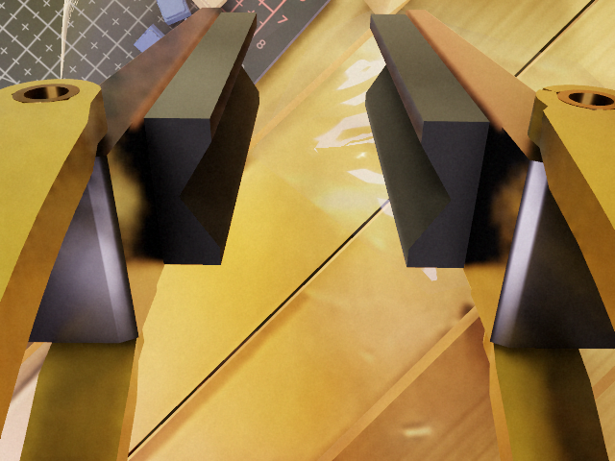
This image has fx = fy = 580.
In the photo, the surface at (584, 26) is found to the right of the gripper.
The approach depth from the fingertips to the surface at (584, 26) is about 0.07 m.
Distance from the claw tips to the surface at (304, 274) is estimated at 0.08 m.
Aligning the claw with the surface at (326, 333) in the gripper's frame takes 0.00 m to the right and 0.09 m down.
In this image, the depth of the surface at (326, 333) is roughly 0.19 m.
